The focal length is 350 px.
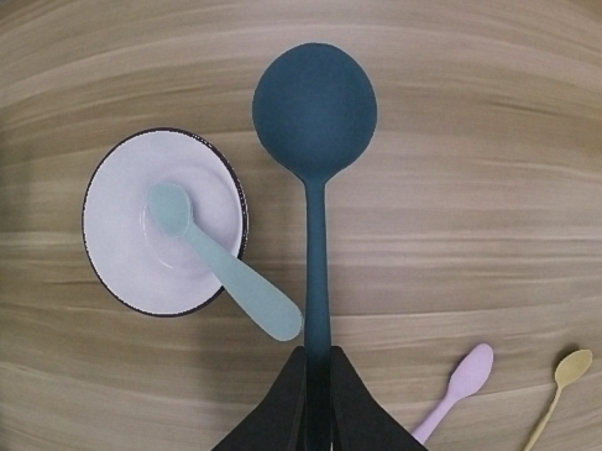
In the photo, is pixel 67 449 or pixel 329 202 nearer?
pixel 329 202

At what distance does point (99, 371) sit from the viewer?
267mm

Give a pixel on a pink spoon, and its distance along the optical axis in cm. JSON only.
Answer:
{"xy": [471, 365], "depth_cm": 23.9}

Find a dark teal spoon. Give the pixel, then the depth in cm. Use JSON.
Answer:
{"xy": [297, 90], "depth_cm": 11.2}

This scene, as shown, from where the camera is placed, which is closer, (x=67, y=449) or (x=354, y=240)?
(x=354, y=240)

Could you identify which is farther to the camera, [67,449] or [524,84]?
[67,449]

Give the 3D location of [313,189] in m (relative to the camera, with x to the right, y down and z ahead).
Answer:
(0.004, -0.011, 0.108)

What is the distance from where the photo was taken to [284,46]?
247 millimetres

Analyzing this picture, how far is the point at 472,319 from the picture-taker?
24.8 cm

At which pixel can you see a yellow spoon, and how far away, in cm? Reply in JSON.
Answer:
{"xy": [580, 361], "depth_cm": 23.5}

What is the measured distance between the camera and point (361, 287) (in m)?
0.252

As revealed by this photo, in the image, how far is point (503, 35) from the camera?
0.236 m

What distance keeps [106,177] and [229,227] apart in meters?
0.094

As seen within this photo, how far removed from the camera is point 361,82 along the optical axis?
0.110m

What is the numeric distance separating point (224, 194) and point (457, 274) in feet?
0.606

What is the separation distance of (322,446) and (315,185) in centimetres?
8.1

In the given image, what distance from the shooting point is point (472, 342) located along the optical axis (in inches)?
9.80

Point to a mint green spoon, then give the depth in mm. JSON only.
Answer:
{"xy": [239, 282], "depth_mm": 180}

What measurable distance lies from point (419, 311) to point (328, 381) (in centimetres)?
17.6

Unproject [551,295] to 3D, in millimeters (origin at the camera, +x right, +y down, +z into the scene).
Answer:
(216, 57, 243)

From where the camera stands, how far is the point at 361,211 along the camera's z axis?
249 mm
